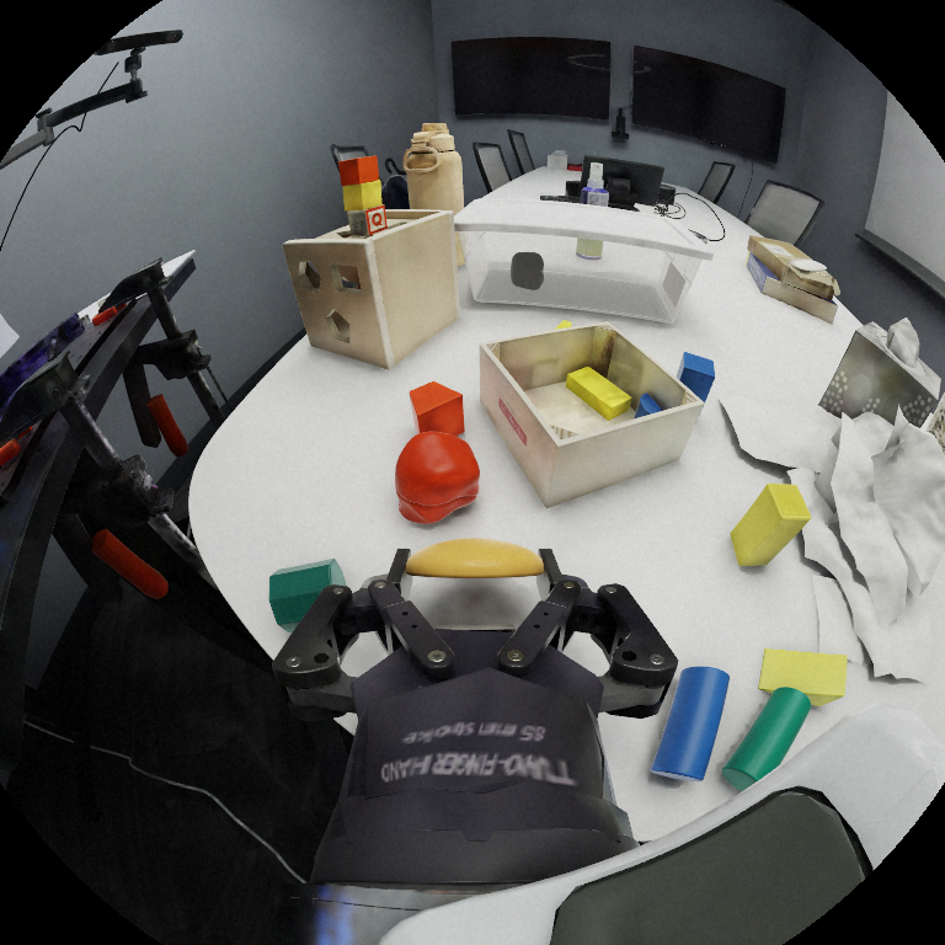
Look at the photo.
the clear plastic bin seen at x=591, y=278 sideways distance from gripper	Right by 14.9 centimeters
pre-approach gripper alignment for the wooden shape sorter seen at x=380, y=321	Left by 9.1 centimeters, then up by 15.4 centimeters
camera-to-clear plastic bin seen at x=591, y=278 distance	43.5 centimeters
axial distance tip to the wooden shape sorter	18.5 centimeters
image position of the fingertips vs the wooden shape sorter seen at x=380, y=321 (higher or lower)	Lower
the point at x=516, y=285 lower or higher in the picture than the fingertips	Higher
